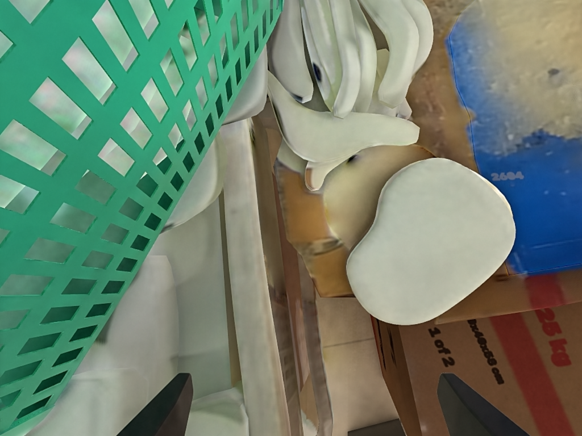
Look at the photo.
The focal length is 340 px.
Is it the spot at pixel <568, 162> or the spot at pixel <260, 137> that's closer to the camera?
The spot at pixel <568, 162>.
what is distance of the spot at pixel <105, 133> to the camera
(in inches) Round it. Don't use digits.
Five inches.
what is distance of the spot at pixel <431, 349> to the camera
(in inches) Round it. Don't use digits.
Fifteen inches.
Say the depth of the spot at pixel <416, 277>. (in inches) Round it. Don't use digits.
Eleven inches.
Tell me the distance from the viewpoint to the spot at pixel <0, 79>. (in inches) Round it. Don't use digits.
Three inches.
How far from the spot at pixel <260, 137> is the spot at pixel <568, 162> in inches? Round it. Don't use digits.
Seventeen inches.
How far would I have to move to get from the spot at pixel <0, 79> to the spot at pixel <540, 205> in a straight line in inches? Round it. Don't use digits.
Fifteen inches.
